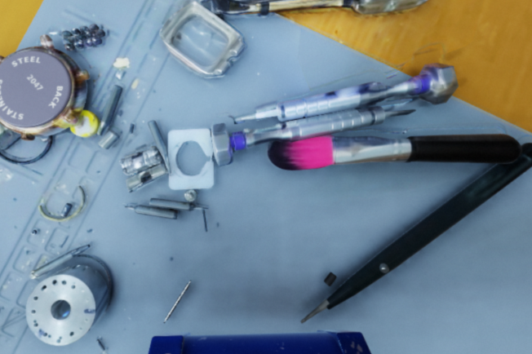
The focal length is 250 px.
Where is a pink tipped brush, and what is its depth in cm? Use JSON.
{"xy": [313, 158], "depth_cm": 12.6}
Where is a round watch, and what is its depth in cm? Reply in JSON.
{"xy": [38, 91], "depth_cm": 11.9}
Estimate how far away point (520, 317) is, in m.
0.133
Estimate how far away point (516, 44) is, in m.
0.143
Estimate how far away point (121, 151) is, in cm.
13.3
